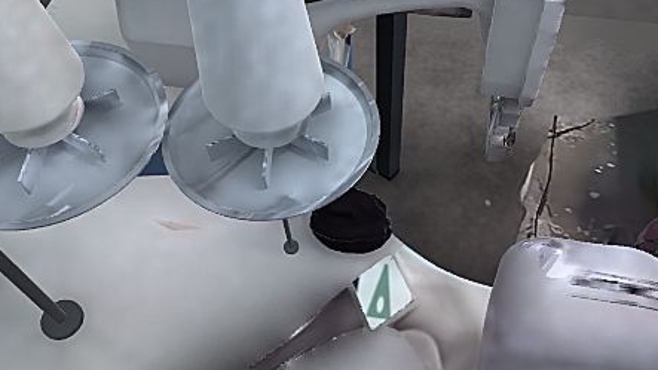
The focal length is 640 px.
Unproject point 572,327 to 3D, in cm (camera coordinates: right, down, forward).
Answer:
(13.9, 8.1, 35.9)

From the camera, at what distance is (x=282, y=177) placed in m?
0.374

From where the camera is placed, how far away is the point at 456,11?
88.7 centimetres

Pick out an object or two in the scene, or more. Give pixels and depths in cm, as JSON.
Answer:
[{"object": "white diamond-shaped label", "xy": [394, 296], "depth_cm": 62.1}, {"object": "rounded case", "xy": [538, 348], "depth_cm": 36.8}, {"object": "thread stand", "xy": [294, 182], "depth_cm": 37.2}]

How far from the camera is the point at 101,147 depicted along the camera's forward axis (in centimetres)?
38.6

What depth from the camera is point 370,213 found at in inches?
24.21

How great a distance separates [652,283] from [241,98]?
25.7 cm

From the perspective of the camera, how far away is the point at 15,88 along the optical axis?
1.063 feet

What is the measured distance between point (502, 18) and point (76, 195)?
35.7cm

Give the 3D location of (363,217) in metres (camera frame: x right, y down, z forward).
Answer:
(0.033, 0.031, 0.617)

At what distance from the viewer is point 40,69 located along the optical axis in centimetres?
32.8

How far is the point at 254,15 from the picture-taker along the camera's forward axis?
0.286 m

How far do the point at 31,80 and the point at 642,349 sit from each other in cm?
35.6

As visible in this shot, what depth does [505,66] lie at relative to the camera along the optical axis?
1.843ft

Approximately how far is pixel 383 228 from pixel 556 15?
25.2 cm
